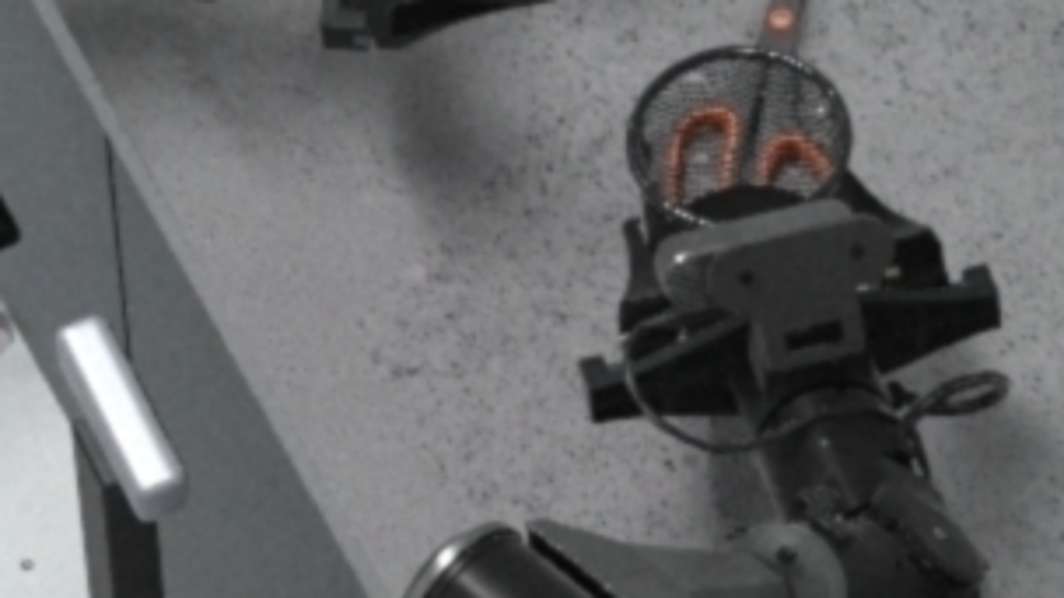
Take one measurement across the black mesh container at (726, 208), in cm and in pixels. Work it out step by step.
Actual size ≈ 9.0 cm
Opposite edges: (630, 165), (846, 105)
Size in the image = √((846 − 630)² + (165 − 105)²) = 224 px
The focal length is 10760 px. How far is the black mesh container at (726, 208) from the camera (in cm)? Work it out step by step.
Depth = focal length × actual size / size in the image = 10760 × 9.0 / 224 = 432.3 cm
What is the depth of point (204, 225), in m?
4.476
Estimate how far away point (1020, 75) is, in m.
4.512
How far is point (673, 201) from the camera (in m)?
4.387
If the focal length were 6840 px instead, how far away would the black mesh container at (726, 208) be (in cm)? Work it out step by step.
Depth = focal length × actual size / size in the image = 6840 × 9.0 / 224 = 274.8 cm
